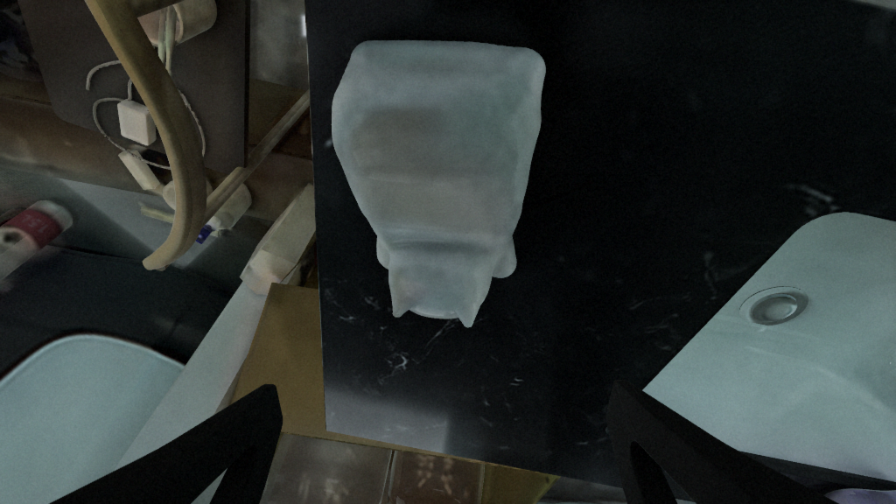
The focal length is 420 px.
Any idea how wide the white cat figurine at [451, 192] is? Measure in millimeters.
Answer:
77 millimeters
The white charger at [138, 118] or the white cat figurine at [451, 192], which one's closer?
Answer:
the white cat figurine
